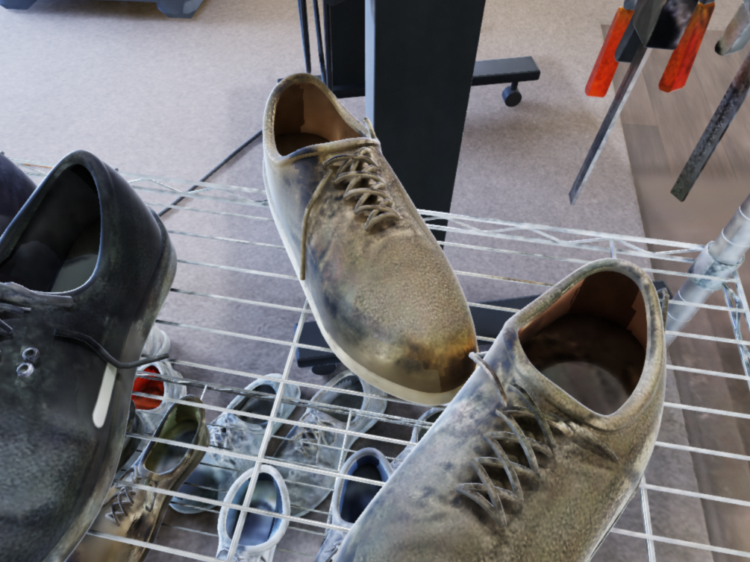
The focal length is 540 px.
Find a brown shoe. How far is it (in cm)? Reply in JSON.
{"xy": [549, 493], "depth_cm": 26.1}
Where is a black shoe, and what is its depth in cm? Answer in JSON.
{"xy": [13, 424], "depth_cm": 28.9}
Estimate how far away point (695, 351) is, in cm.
105.6
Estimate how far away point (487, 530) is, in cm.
25.2
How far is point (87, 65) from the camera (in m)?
1.73
